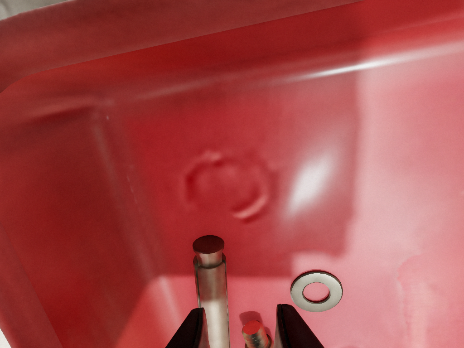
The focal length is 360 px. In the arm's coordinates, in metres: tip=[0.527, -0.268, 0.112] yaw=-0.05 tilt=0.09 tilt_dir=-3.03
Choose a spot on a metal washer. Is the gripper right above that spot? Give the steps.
Metal washer: pixel (295, 292)
Spot straight below the gripper: (243, 269)
Gap right in the image ≈ 0.016 m
Gap up in the image ≈ -0.008 m
Image right, in the arm's axes = (cos(yaw), sin(yaw)) = (cos(-0.05), sin(-0.05)) = (0.999, -0.050)
Image up, in the arm's axes = (-sin(yaw), cos(yaw)) = (0.050, 0.999)
Move = gap right * image right + gap up * image up = 0.016 * (0.999, -0.050) + (-0.008) * (0.050, 0.999) = (0.016, -0.009) m
Target = tip + move = (0.527, -0.268) + (0.016, -0.009) = (0.543, -0.277) m
Length of the move = sqrt(0.016^2 + (-0.009)^2) = 0.018 m
Lined up (within 0.02 m)? 0.018 < 0.02, so yes
